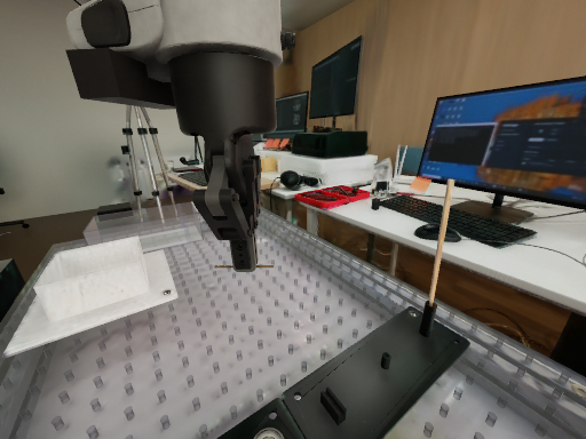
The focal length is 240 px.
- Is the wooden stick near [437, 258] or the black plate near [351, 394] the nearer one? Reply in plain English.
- Comparing the wooden stick near [437, 258] with the black plate near [351, 394], the nearer to the camera is the black plate.
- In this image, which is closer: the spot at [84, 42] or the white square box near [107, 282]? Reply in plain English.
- The nearer to the camera, of the spot at [84, 42] and the white square box near [107, 282], is the spot at [84, 42].
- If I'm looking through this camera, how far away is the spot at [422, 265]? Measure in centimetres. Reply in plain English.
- In camera coordinates, the spot at [422, 265] has a depth of 183 centimetres.
